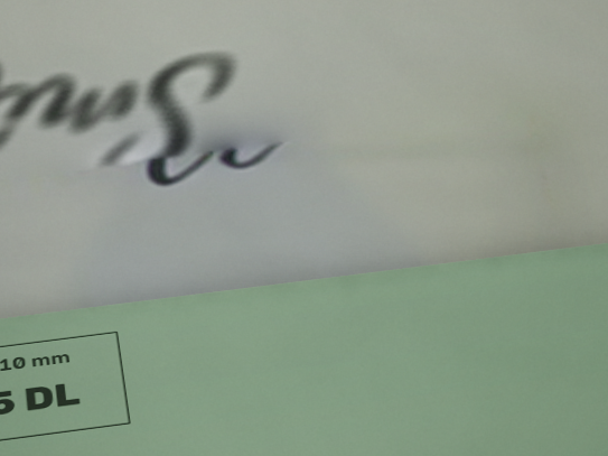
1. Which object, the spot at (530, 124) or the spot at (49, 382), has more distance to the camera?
The spot at (530, 124).
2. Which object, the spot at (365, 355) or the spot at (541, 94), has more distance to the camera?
The spot at (541, 94).
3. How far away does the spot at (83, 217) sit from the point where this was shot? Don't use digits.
Four hundred thirty-six millimetres.
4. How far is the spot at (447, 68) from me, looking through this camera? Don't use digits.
Four hundred seventy-two millimetres.
